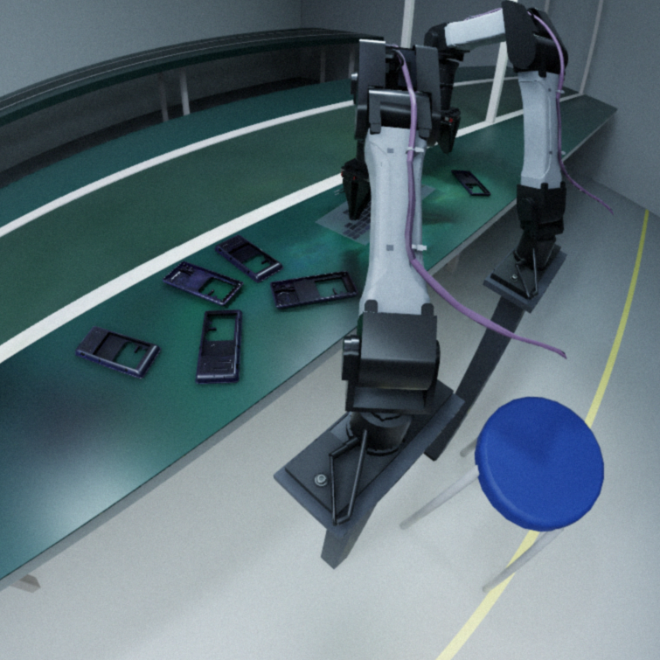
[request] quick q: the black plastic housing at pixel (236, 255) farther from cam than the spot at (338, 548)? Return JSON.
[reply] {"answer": false}
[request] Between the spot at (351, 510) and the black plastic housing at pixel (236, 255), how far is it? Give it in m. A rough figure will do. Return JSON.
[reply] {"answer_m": 0.45}
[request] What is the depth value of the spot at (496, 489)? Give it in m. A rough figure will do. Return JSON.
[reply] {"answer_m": 0.70}
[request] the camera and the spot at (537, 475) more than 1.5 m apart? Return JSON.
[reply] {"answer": false}
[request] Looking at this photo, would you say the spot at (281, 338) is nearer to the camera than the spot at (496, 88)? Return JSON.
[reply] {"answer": true}
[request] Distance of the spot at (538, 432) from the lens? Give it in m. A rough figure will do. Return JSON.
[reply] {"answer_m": 0.78}
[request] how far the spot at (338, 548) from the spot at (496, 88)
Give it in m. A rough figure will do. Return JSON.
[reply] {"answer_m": 1.54}
